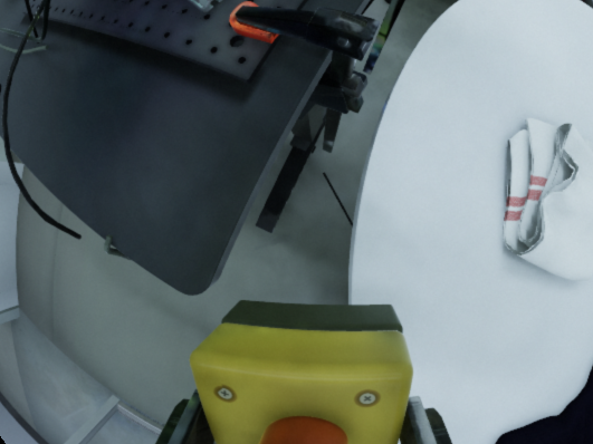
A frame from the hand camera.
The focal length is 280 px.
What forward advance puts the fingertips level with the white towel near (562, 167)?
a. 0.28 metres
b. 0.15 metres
b.
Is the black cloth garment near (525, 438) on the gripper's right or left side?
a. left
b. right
b.
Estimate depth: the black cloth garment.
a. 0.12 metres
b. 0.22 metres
b.
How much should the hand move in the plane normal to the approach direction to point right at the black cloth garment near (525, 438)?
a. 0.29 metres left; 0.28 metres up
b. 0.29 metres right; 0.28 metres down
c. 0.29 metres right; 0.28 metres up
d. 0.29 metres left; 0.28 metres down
b.
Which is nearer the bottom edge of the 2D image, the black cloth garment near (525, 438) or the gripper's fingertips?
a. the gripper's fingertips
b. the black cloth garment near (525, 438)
b.
